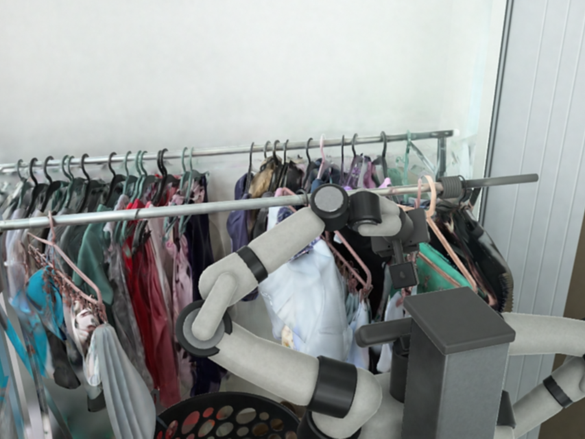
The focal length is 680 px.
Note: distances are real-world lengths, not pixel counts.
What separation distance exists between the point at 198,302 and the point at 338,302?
1.739 ft

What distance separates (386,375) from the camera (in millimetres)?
1217

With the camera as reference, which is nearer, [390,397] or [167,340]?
[390,397]

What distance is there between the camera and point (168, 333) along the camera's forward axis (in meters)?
1.89

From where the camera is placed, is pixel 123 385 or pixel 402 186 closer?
pixel 123 385

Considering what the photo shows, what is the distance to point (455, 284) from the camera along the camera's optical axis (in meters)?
1.56

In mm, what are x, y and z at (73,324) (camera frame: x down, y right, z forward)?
(233, -485, 1493)

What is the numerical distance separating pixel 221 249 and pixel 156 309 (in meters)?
0.35

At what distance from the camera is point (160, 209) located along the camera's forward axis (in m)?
1.50

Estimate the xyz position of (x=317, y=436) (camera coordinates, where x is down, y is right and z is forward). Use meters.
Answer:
(0.349, 0.040, 1.095)

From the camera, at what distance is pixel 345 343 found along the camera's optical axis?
150.5 centimetres

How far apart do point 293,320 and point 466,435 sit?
0.67 m

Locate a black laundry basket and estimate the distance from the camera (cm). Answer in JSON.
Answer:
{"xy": [179, 413], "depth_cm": 176.3}

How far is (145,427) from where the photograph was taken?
4.996 feet

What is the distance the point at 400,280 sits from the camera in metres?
1.17

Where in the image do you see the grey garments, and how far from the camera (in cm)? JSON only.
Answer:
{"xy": [129, 411], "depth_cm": 146.9}

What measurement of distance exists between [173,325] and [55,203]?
48.0 centimetres

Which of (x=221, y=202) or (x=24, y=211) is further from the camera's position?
(x=24, y=211)

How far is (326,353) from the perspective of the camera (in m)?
1.51
